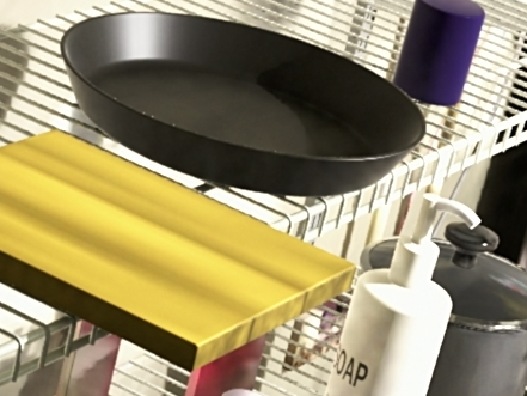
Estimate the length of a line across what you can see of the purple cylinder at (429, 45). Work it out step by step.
True span ~ 5.6 cm
Edge pixels: (403, 38), (473, 58)
Apparent span = sqrt((473 - 403)**2 + (58 - 38)**2) = 73 px
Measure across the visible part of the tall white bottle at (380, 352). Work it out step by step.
True span ~ 7.9 cm
Edge pixels: (340, 341), (433, 367)
Apparent span = sqrt((433 - 340)**2 + (367 - 341)**2) = 97 px
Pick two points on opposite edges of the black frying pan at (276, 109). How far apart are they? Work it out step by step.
True span ~ 25.1 cm
Edge pixels: (63, 62), (413, 149)
Apparent span = sqrt((413 - 63)**2 + (149 - 62)**2) = 361 px
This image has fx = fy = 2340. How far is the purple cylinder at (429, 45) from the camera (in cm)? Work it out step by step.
Distance = focal length * true span / apparent span = 2340 * 5.6 / 73 = 179.5 cm
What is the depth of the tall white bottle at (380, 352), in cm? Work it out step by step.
Distance = focal length * true span / apparent span = 2340 * 7.9 / 97 = 190.6 cm
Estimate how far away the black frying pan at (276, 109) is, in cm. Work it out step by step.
Distance = focal length * true span / apparent span = 2340 * 25.1 / 361 = 162.7 cm
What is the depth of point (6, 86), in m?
1.78
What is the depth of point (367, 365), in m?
1.90
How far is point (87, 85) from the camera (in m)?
1.55
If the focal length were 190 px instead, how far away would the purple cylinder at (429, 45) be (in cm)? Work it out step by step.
Distance = focal length * true span / apparent span = 190 * 5.6 / 73 = 14.6 cm
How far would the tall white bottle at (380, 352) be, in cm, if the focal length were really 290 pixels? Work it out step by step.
Distance = focal length * true span / apparent span = 290 * 7.9 / 97 = 23.6 cm
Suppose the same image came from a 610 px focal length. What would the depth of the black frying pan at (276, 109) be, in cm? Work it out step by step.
Distance = focal length * true span / apparent span = 610 * 25.1 / 361 = 42.4 cm
